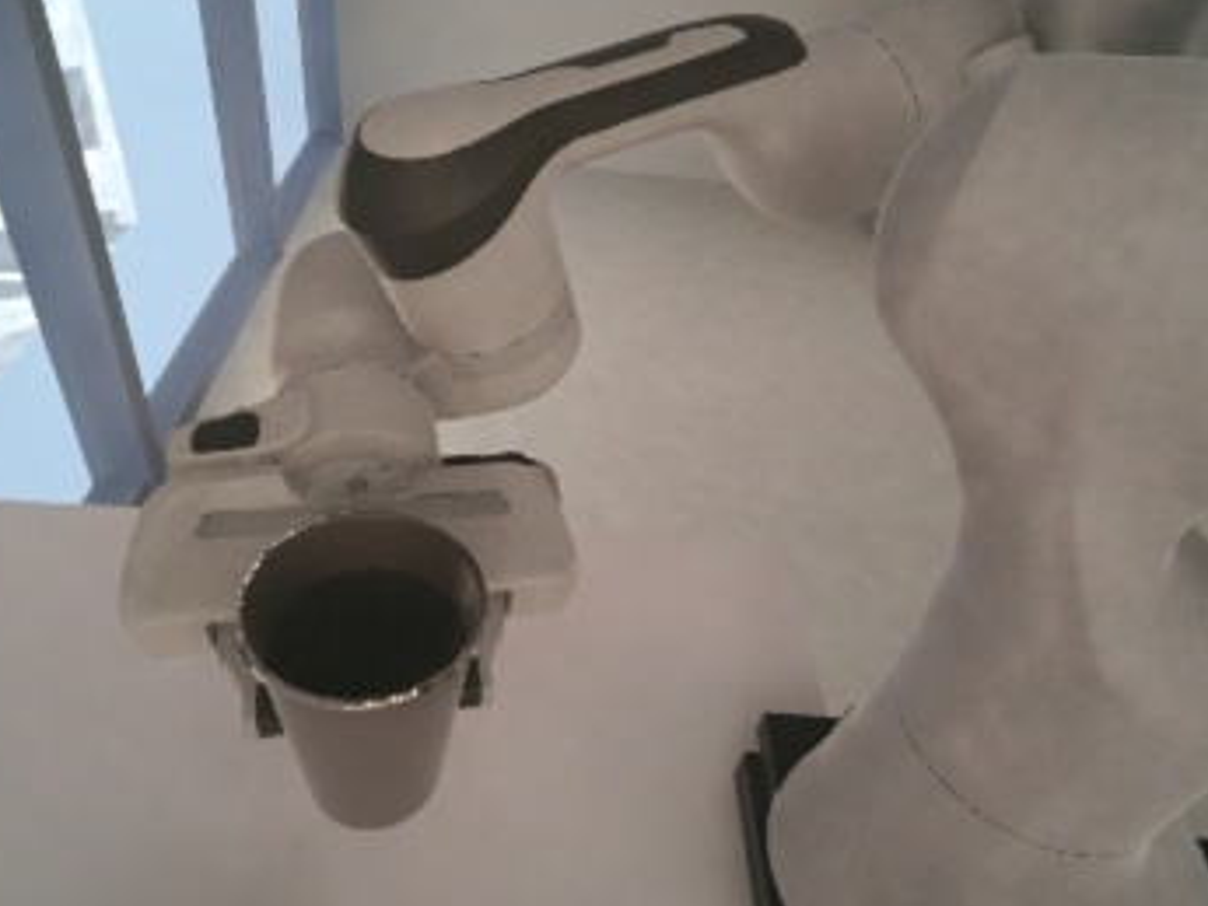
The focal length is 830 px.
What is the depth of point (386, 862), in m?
0.450
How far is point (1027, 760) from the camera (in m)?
0.289
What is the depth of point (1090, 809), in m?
0.287
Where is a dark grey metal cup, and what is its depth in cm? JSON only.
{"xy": [358, 711], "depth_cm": 27.6}
